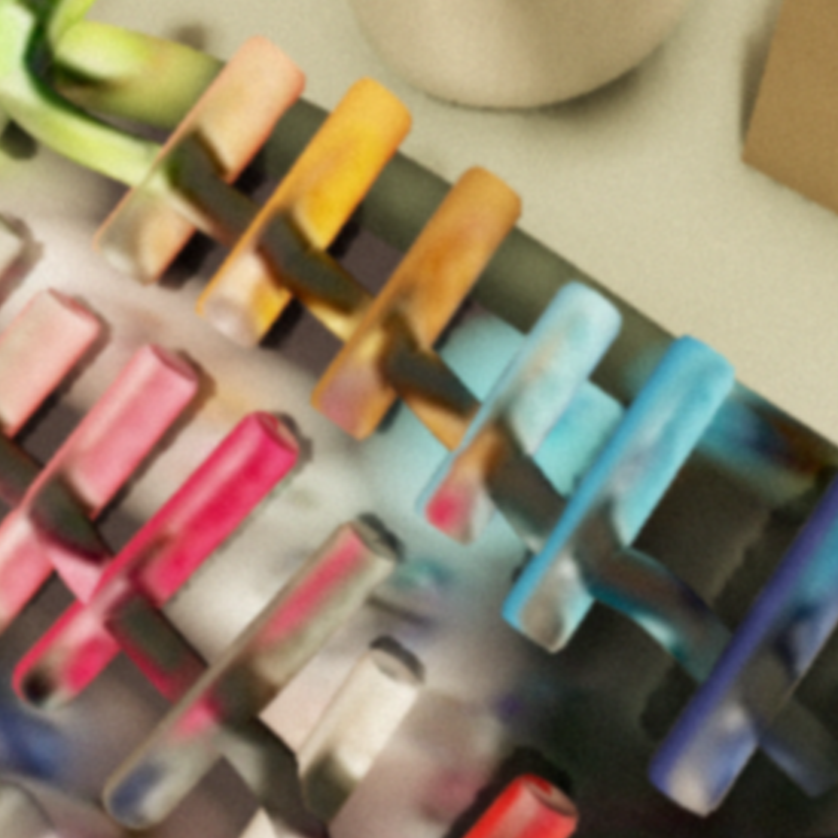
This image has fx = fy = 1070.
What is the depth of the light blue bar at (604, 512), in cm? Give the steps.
Actual size ≈ 4.7 cm
Edges: (526, 633), (712, 347)
Apparent size = sqrt((712 - 526)^2 + (633 - 347)^2) = 341 px
Depth = focal length * actual size / apparent size = 1070 * 4.7 / 341 = 14.7 cm
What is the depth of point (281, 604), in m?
0.16
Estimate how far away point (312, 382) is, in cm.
17.8
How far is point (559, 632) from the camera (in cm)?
14.9
